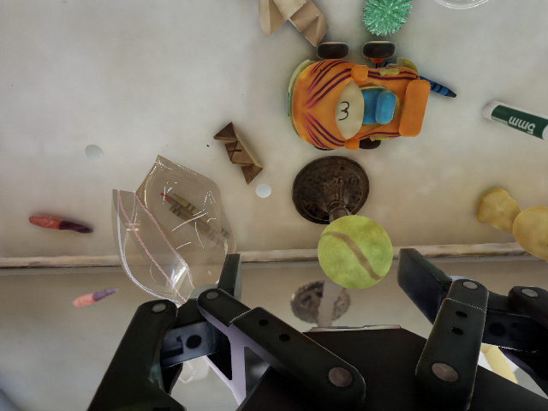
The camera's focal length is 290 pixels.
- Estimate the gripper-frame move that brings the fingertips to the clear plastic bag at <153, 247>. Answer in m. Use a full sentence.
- In gripper coordinates, the offset from the fingertips to the clear plastic bag at <153, 247> is 0.128 meters to the left, 0.032 meters down and 0.089 meters forward.
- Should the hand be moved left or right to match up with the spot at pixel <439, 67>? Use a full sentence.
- Relative to the gripper, the spot at pixel <439, 67> is on the right.
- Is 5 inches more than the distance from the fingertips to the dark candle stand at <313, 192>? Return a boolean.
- false
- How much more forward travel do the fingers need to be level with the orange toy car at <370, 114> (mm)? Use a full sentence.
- Depth-wise, along the approach, the orange toy car at <370, 114> lies in front of the fingers by 123 millimeters.
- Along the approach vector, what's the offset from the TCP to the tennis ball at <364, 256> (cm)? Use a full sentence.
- Depth-wise, along the approach, the tennis ball at <364, 256> lies in front of the fingers by 5.1 centimeters.
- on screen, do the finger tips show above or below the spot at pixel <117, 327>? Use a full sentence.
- In the picture, the finger tips are above the spot at pixel <117, 327>.
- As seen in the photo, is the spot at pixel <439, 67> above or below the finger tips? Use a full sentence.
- In the photo, the spot at pixel <439, 67> is above the finger tips.
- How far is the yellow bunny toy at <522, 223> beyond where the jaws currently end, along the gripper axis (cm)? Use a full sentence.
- For the fingertips to be even with the yellow bunny toy at <522, 223>, the arm must advance 11.9 centimeters.
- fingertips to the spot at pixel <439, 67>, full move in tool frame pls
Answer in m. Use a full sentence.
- In the end effector's own frame, reaching the spot at pixel <439, 67> takes a move of 0.146 meters to the right, 0.127 meters up and 0.156 meters forward.
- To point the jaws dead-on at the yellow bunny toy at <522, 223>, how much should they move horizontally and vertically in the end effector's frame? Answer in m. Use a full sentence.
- Aligning the claw with the yellow bunny toy at <522, 223> in the gripper frame takes 0.236 meters to the right and 0.026 meters down.
